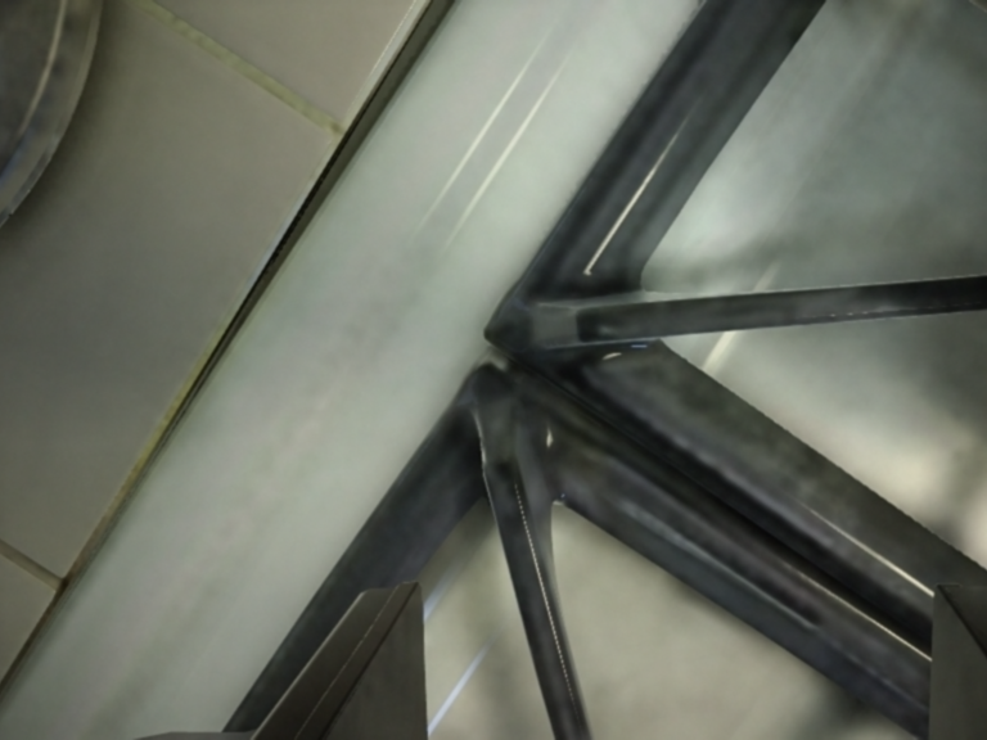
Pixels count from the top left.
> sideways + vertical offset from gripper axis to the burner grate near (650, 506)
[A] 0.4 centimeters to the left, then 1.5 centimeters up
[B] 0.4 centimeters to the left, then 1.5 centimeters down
[B]
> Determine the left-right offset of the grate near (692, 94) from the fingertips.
0.5 centimeters to the right
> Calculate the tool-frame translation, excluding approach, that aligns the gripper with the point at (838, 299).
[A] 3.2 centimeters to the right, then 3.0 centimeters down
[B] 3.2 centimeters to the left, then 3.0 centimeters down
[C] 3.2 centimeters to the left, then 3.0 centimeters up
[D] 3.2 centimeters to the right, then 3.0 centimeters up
[D]
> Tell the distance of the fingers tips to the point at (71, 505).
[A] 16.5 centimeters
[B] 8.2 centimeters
[A]
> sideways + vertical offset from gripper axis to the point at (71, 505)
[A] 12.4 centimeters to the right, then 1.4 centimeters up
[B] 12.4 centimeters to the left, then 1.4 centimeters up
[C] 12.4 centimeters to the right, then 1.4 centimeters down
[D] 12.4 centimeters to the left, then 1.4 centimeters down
[D]
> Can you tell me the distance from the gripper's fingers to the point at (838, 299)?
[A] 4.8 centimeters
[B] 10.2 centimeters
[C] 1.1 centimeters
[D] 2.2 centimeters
[B]
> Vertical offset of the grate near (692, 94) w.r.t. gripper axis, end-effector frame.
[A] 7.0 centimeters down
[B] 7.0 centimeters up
[B]
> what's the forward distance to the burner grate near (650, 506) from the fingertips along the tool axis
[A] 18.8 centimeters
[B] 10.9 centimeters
[B]
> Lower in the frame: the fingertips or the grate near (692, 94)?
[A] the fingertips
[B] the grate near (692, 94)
[A]
